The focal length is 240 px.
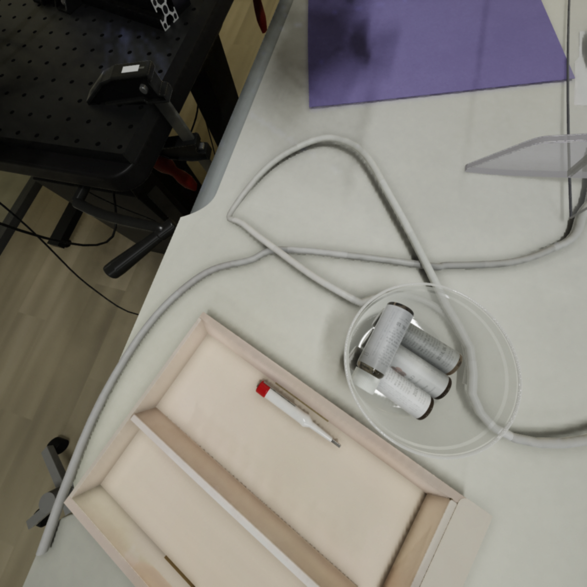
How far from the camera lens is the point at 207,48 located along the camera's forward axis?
0.357m

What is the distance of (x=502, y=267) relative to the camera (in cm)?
24.8

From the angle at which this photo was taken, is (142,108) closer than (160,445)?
No

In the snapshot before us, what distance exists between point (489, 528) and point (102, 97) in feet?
1.929

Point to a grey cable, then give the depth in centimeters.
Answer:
[57, 504], 22.7 centimeters

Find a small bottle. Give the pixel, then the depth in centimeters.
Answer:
[429,347], 21.1 centimeters

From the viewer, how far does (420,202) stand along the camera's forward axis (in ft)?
0.908

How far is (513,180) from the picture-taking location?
27.1 centimetres

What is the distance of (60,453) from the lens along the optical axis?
94.8 centimetres

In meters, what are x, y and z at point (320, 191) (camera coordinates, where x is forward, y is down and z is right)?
(0.295, -0.125, 0.034)

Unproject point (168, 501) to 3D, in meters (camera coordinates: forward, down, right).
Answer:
(0.224, 0.194, -0.117)

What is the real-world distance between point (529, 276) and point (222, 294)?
322 mm

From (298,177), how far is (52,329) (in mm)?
1395

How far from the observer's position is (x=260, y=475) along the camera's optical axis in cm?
22.1

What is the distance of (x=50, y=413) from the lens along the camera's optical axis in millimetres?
994

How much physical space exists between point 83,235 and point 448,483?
5.350 feet

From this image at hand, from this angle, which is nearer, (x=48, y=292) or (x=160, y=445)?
(x=160, y=445)

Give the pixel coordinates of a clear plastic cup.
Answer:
[472,418]

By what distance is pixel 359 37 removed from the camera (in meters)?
0.352

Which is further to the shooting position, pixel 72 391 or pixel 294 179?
pixel 72 391
